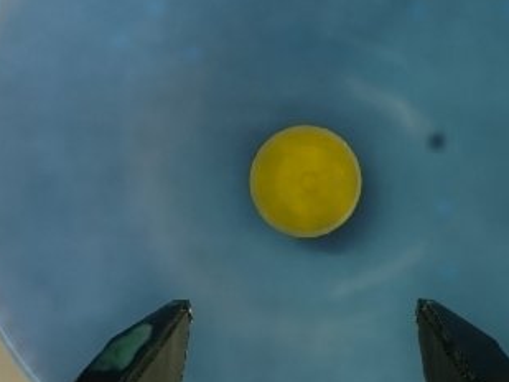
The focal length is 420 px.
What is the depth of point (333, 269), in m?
0.133
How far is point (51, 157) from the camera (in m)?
0.097
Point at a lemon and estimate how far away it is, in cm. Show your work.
Location: (295, 162)
Endpoints: (305, 125), (305, 237)
Span in the image = 237 − 125 = 112 px
True span ≈ 3.1 cm
Distance from the camera = focal length × true span ÷ span in the image = 420 × 3.1 ÷ 112 = 11.6 cm
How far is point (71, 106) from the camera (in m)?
0.098
